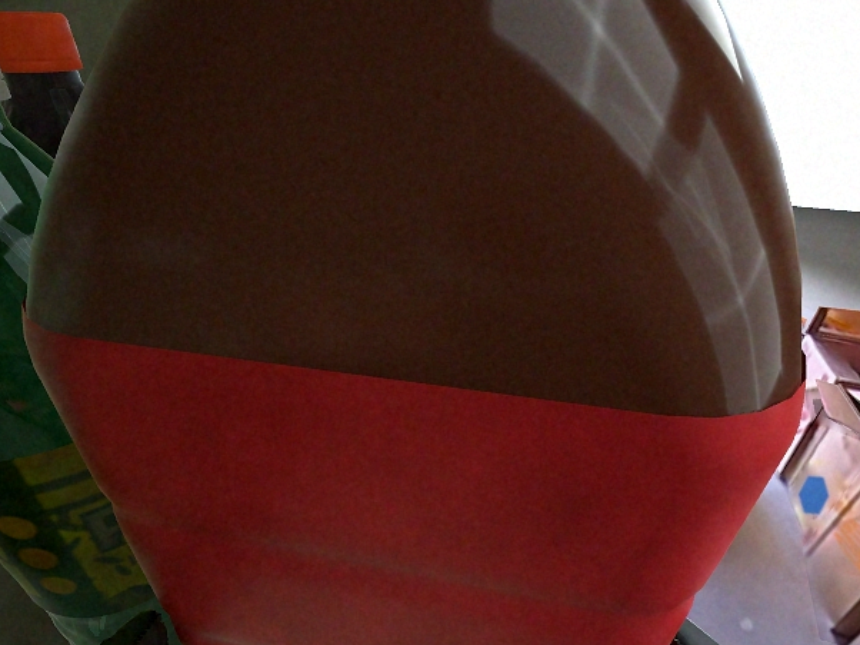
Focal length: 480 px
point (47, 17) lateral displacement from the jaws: 13.1cm to the left.
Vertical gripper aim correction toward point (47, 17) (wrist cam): Up.
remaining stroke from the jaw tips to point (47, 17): 15.1cm.
